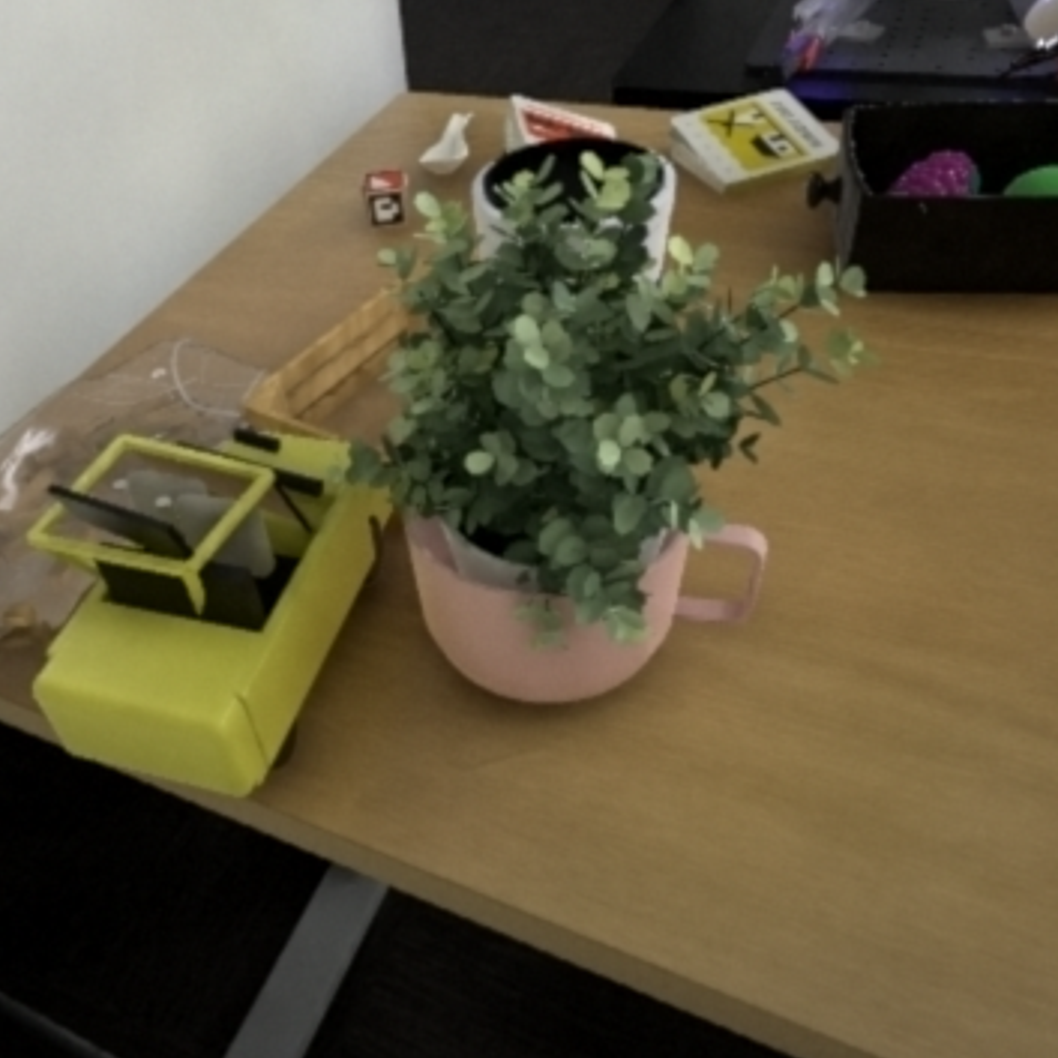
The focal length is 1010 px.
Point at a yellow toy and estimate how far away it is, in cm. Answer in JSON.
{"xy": [217, 627], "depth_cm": 41.7}
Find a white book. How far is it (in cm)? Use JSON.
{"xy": [777, 142], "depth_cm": 77.9}
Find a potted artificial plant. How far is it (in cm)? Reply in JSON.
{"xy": [520, 454], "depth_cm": 36.4}
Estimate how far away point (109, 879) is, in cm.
129.2
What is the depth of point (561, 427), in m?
0.35
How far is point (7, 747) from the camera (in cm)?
146.1
